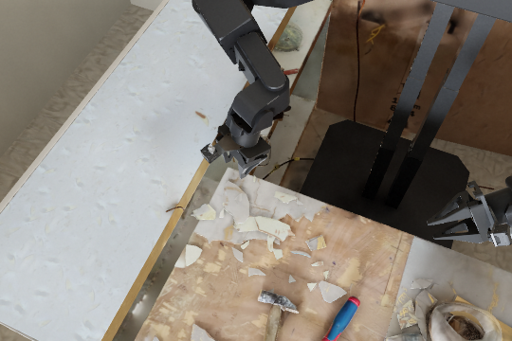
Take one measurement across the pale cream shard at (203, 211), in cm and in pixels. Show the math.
Real span ≈ 5.5 cm
Edge pixels: (192, 211), (216, 211)
Apparent span = 216 − 192 = 24 px
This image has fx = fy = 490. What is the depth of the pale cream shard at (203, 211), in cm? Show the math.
Depth = focal length × real span / apparent span = 490 × 5.5 / 24 = 112.3 cm
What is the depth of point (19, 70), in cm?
223.6
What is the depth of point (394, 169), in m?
1.989
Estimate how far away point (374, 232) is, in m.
1.100
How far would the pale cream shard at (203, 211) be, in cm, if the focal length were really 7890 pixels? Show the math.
Depth = focal length × real span / apparent span = 7890 × 5.5 / 24 = 1808.1 cm
